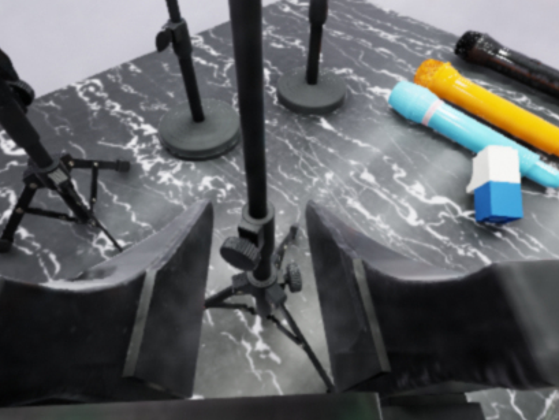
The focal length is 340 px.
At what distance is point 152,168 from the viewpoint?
0.42 metres

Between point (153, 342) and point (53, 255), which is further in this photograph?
point (53, 255)

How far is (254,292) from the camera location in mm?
246

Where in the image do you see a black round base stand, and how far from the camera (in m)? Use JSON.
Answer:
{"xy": [204, 132], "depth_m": 0.437}

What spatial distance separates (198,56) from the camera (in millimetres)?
587

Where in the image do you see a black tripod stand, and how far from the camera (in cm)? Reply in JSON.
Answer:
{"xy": [261, 283], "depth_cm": 23.8}

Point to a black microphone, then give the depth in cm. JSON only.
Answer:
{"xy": [502, 56], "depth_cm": 53.7}

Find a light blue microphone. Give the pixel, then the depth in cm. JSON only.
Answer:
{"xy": [469, 134], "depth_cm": 43.4}

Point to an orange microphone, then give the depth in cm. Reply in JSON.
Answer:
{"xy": [532, 129], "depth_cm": 44.4}

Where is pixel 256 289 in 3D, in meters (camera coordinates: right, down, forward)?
(-0.017, 0.057, 0.241)

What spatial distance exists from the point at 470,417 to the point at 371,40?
681mm

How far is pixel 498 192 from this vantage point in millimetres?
362

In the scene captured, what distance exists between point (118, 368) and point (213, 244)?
301mm

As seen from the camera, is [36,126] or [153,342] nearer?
[153,342]

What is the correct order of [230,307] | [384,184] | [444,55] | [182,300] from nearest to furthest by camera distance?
1. [182,300]
2. [230,307]
3. [384,184]
4. [444,55]

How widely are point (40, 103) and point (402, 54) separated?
23.72 inches

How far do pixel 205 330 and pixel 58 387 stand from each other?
278mm

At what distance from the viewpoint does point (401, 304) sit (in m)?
0.06

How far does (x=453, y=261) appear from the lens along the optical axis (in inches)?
13.95

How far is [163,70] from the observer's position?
55.9 cm

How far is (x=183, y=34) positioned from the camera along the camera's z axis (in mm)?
353

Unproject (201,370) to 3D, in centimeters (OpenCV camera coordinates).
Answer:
(-6.7, 13.7, 28.6)
